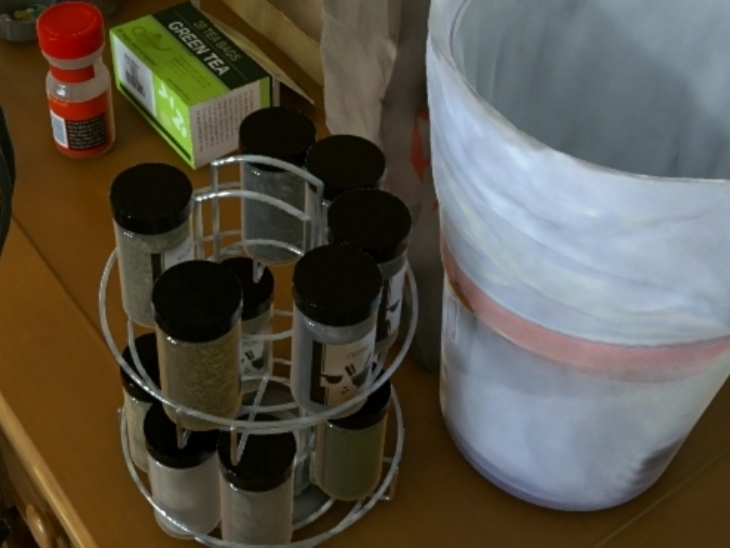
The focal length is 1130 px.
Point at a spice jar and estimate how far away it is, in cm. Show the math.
Pixel: (339, 345)
Edge pixels: (291, 328), (375, 330)
Size in the image = √((375 − 291)² + (330 − 328)²) = 84 px
Actual size ≈ 4.3 cm
Distance from the camera = focal length × actual size / size in the image = 1130 × 4.3 / 84 = 57.8 cm
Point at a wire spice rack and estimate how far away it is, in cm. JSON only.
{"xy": [311, 502], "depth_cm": 72.2}
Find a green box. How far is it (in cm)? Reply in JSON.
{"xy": [211, 94], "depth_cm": 92.9}
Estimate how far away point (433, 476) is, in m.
0.743
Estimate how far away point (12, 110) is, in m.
1.022
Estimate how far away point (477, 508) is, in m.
0.726
